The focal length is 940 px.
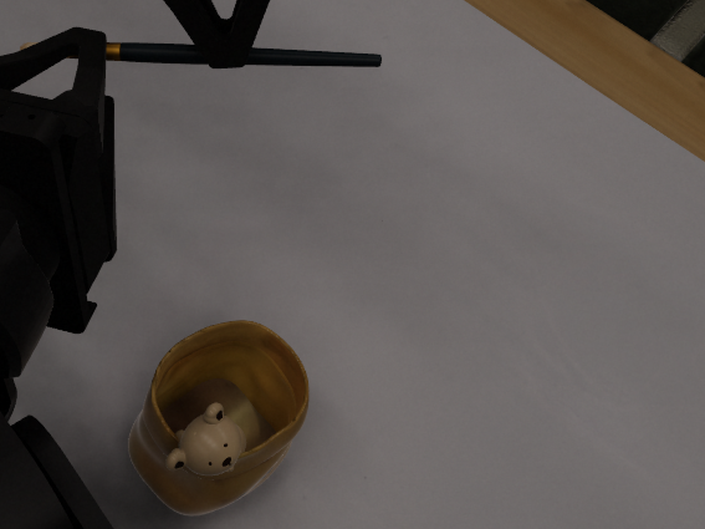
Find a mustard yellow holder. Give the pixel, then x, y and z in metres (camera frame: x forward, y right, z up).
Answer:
[251, 391], at (0.508, -0.055, -0.069)

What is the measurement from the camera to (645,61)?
761mm

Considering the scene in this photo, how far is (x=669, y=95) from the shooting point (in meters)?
0.748

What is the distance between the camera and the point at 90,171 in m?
0.325

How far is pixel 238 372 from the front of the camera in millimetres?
508

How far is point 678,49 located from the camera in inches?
68.70

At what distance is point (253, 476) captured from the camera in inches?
17.48

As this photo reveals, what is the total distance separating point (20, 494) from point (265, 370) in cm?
25.5

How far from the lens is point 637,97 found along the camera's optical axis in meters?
0.739

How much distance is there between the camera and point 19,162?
0.968 feet

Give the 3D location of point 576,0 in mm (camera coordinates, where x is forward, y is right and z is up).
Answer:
(779, 176, 210)

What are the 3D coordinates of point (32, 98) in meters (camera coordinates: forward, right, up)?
(0.316, -0.111, 0.057)

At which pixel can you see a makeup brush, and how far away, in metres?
(267, 59), 0.387 metres

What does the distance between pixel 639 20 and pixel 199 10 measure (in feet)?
5.269
